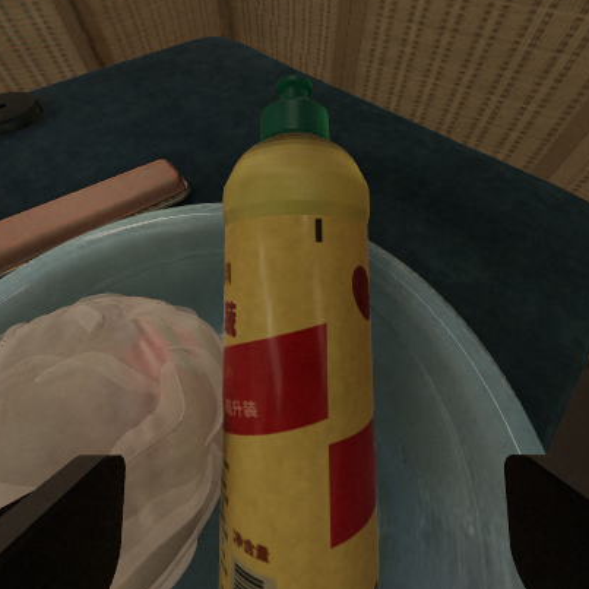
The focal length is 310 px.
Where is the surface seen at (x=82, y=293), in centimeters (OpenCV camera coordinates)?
(-11.8, -0.5, 17.0)

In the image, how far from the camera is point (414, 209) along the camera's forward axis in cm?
30.2

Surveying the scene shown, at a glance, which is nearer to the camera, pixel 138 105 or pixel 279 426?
pixel 279 426

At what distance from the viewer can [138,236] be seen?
0.540 feet

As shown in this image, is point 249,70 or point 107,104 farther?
point 249,70

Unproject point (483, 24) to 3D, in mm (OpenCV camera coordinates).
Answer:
(360, -523, 507)

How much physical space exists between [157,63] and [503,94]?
679 millimetres

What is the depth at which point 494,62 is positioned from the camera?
54.3 cm

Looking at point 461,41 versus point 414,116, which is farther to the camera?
point 414,116

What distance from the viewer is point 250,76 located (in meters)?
0.434

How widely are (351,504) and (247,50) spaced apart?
2.099ft

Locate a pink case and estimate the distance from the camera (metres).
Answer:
(18, 231), 0.248 metres

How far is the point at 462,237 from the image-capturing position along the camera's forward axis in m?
0.286

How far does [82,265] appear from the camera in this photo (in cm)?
15.9

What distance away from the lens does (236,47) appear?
487 millimetres

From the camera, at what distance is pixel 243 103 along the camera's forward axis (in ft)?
1.301

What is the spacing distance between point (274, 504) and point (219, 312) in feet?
0.456

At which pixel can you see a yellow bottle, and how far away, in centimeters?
(325,496), 10.8 centimeters

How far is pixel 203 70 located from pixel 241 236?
500 millimetres
